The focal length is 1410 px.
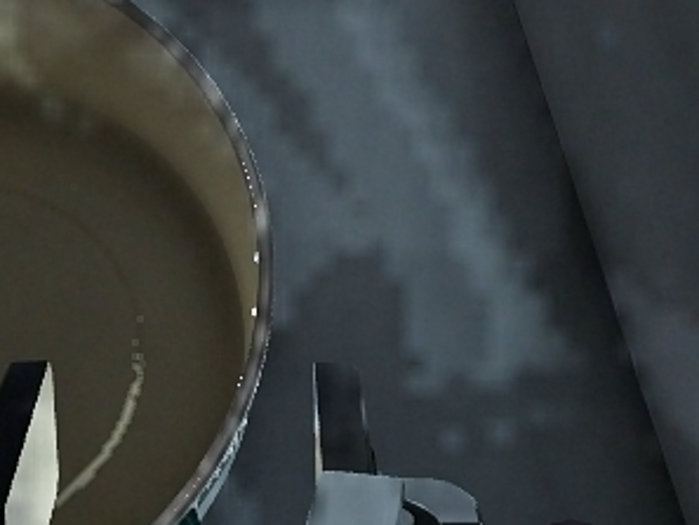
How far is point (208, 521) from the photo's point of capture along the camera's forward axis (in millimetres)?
279

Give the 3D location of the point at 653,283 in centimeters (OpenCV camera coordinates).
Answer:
(5.8, 0.4, 27.5)

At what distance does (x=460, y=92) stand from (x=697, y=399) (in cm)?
8.7

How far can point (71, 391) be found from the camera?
11.10 inches

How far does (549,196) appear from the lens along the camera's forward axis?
12.04 inches

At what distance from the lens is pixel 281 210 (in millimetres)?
300

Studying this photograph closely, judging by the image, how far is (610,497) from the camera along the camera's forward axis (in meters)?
0.287

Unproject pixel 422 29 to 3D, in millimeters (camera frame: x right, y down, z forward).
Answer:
(16, -52, 316)

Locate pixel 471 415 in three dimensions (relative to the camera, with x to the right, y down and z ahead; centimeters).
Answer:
(2.5, 3.1, 29.0)

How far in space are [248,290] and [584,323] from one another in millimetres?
76

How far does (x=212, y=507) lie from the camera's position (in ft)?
0.919

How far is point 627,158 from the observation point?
27.3 cm

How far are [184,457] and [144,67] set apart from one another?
7.8cm

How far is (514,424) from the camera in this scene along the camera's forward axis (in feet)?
0.951

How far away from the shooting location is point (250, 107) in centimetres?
30.7

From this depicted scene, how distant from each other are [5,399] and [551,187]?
0.153 m

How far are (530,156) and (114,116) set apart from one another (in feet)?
0.296
